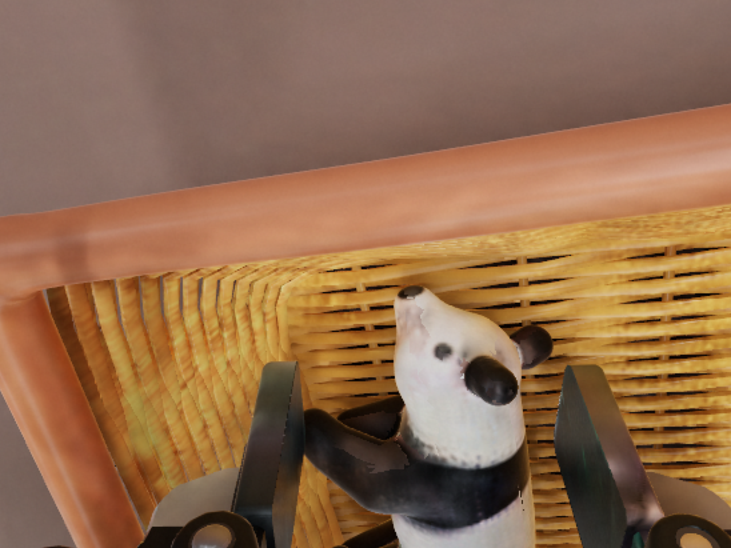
The z-distance from the camera to the spot at 676,34 is 12.9 centimetres.
The range from the camera to the spot at 62,219 is 9.8 centimetres.
Given the spot at 531,204 and the spot at 42,92, the farther one from the lens is the spot at 42,92.
